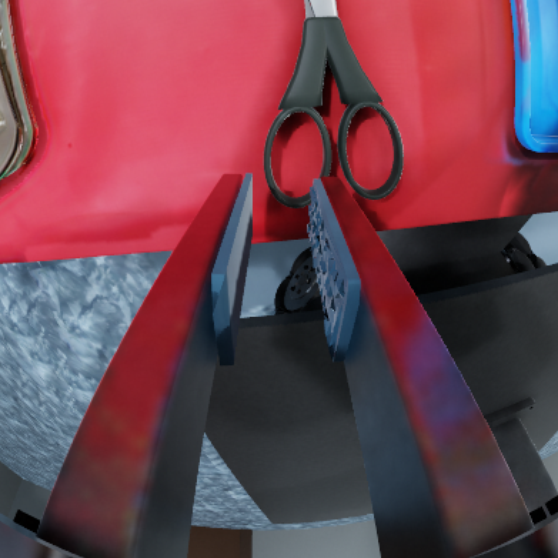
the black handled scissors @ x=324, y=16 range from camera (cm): 7.5
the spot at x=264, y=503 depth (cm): 41.6
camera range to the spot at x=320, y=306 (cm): 36.0
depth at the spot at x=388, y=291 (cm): 4.3
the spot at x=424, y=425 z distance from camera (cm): 2.5
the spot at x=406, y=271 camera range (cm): 35.8
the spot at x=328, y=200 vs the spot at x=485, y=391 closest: spot at x=328, y=200
